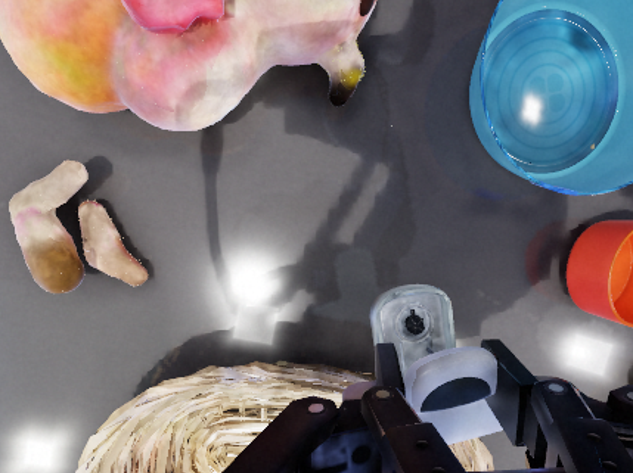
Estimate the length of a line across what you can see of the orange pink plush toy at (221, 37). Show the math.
Physical span ≈ 14.9 cm
Endpoints: (0, 37), (357, 37)
Apparent span = 357 - 0 = 357 px
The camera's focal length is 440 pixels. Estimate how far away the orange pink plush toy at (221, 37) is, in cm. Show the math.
Depth = focal length * physical span / apparent span = 440 * 14.9 / 357 = 18.4 cm
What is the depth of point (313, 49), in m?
0.21
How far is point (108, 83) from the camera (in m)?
0.19
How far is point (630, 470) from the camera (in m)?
0.08
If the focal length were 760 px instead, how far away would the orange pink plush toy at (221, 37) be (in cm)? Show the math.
Depth = focal length * physical span / apparent span = 760 * 14.9 / 357 = 31.7 cm
